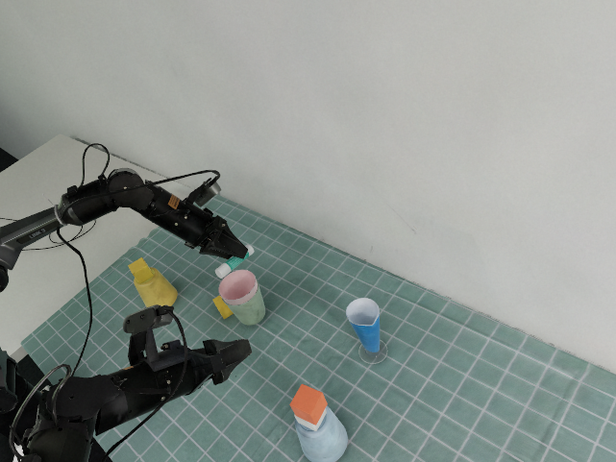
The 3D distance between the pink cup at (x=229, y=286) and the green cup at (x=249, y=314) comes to 0.07 m.
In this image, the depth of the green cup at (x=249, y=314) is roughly 0.92 m.
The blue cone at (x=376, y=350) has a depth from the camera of 0.82 m.
